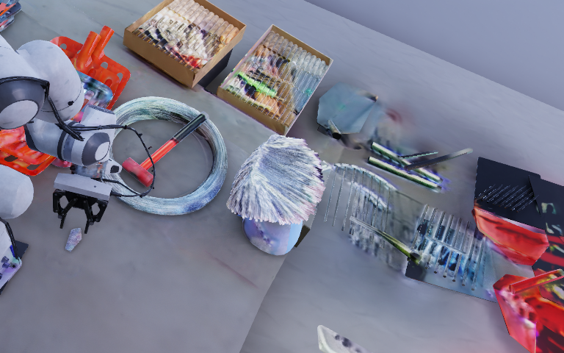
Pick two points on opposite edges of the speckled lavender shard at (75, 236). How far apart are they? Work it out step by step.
Real span ≈ 7.1 cm
Edges: (70, 251), (78, 228)
Apparent span = sqrt((78 - 70)^2 + (251 - 228)^2) = 24 px
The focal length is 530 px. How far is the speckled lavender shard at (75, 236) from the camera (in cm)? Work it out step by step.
Depth = focal length * real span / apparent span = 530 * 7.1 / 24 = 156.8 cm
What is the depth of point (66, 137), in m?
1.223
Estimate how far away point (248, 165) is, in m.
1.519
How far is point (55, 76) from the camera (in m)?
0.944
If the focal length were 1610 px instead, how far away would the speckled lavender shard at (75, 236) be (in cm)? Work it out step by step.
Depth = focal length * real span / apparent span = 1610 * 7.1 / 24 = 476.3 cm
